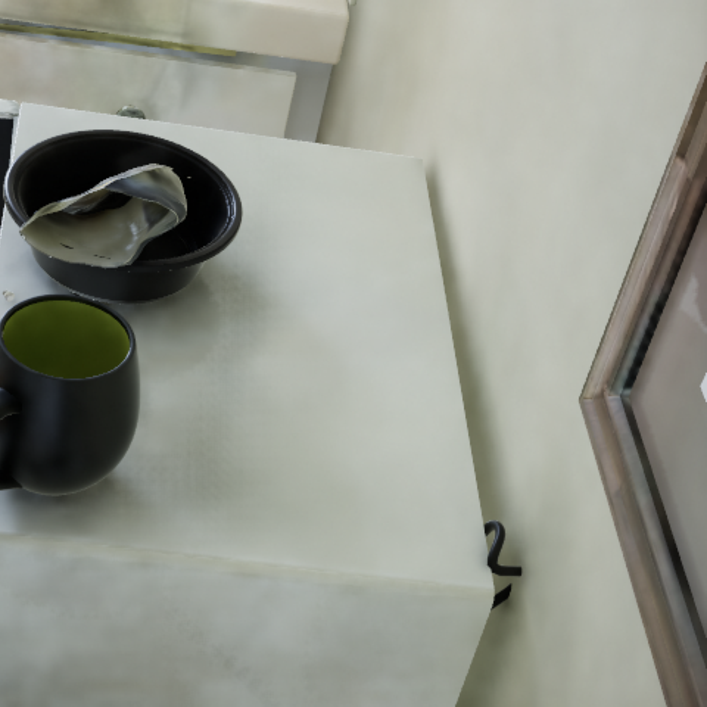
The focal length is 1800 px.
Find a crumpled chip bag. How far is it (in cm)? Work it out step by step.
Pixel: (139, 208)
Opposite edges: (44, 253), (183, 192)
Size in the image = √((183 − 44)² + (253 − 192)²) = 152 px
Actual size ≈ 11.0 cm
Depth = focal length × actual size ÷ size in the image = 1800 × 11.0 ÷ 152 = 130.3 cm
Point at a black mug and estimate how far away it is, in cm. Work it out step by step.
Pixel: (84, 364)
Opposite edges: (24, 488), (95, 300)
Size in the image = √((95 − 24)² + (488 − 300)²) = 201 px
Actual size ≈ 12.8 cm
Depth = focal length × actual size ÷ size in the image = 1800 × 12.8 ÷ 201 = 114.6 cm
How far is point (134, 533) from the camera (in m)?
1.153
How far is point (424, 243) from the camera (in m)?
1.467
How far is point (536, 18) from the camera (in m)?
1.290
